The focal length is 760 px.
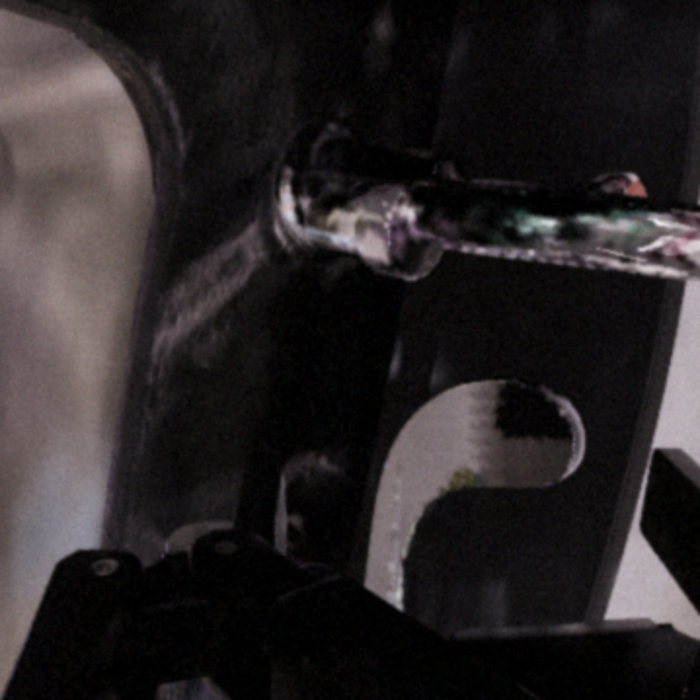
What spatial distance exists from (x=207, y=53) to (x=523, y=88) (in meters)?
0.123

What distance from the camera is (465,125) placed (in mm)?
283

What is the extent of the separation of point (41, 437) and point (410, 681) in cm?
20.5

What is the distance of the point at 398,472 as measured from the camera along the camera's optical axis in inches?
7.90

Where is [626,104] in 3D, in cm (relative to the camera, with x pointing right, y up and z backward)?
(9.5, 8.5, -24.1)

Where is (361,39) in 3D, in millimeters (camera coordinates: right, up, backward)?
(5, 109, -251)

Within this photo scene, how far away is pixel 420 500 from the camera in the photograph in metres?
0.197

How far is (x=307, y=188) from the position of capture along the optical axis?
0.231 meters

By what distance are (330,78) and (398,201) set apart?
154mm

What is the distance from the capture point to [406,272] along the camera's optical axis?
11.1 centimetres

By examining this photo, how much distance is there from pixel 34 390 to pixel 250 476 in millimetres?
143

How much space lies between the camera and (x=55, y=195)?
0.825 feet

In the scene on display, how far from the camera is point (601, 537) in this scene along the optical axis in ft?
0.773

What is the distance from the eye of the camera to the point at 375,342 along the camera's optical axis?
28.7cm

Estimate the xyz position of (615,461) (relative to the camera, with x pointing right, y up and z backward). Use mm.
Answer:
(87, -35, -235)

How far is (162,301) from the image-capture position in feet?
0.691
